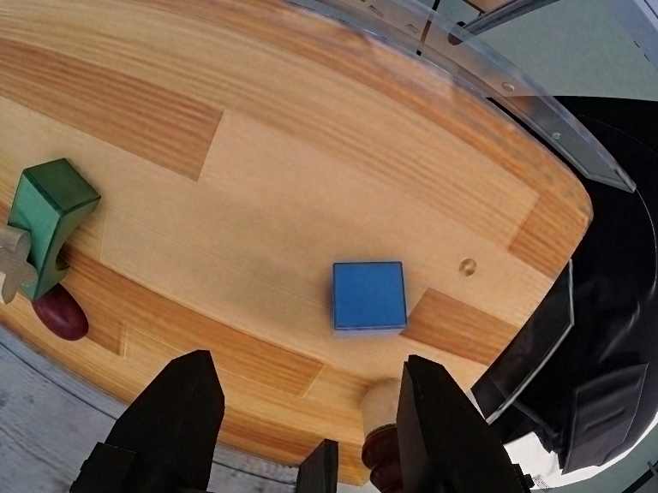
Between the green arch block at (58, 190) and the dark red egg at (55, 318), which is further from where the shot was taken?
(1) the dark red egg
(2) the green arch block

1

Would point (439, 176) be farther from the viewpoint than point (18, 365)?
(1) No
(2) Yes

1

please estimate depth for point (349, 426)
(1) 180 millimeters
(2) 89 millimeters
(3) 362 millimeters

1

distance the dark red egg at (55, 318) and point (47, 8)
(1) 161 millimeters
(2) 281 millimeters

1

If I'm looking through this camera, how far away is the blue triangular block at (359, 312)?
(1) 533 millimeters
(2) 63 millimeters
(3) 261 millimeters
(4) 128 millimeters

4

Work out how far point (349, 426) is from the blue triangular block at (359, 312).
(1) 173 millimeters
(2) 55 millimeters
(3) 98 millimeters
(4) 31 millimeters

3

